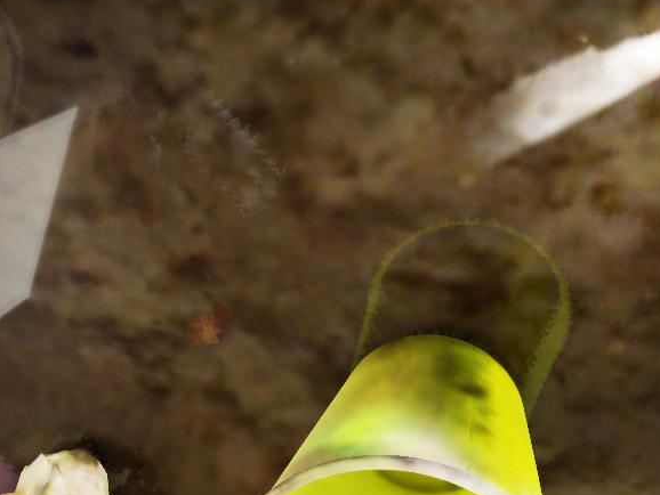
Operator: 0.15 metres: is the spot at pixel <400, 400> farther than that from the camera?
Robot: yes
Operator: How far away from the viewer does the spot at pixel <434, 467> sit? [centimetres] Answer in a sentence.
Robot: The distance between the lens and the spot at pixel <434, 467> is 19.9 centimetres.
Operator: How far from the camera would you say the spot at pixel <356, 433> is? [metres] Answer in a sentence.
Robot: The distance between the lens and the spot at pixel <356, 433> is 0.220 metres.
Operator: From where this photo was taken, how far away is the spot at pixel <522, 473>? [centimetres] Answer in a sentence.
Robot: The spot at pixel <522, 473> sits 22.0 centimetres from the camera.
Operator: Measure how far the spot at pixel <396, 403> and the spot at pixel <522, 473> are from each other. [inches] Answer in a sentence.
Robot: Going straight from the spot at pixel <396, 403> to the spot at pixel <522, 473> covers 1.4 inches.
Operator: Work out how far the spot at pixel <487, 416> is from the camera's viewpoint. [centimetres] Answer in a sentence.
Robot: The spot at pixel <487, 416> appears at a camera distance of 23.3 centimetres.
